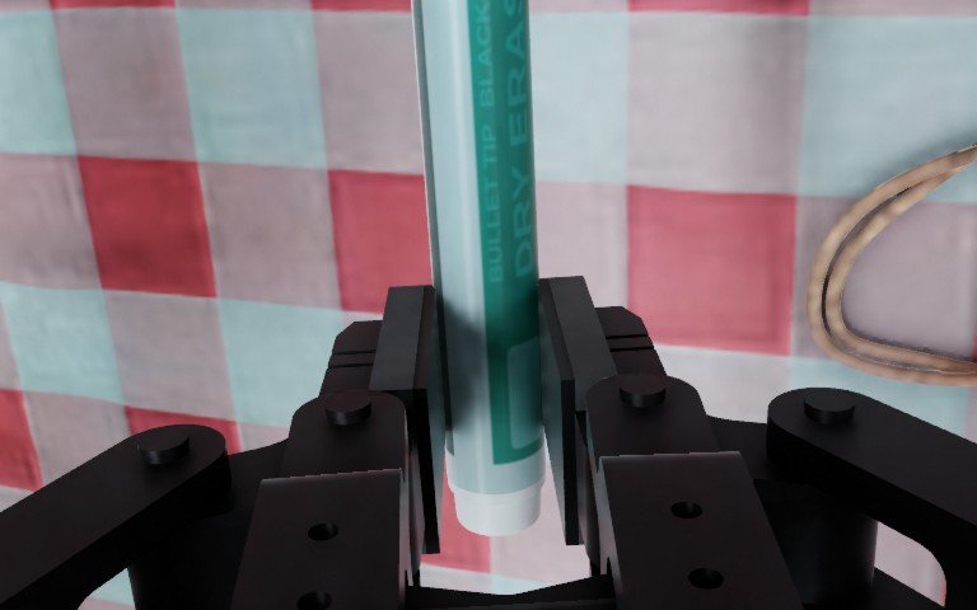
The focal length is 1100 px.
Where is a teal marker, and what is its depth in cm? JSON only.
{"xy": [499, 262], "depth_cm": 14.6}
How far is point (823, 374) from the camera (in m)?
0.27
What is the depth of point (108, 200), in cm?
32.1
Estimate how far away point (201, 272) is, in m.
0.32
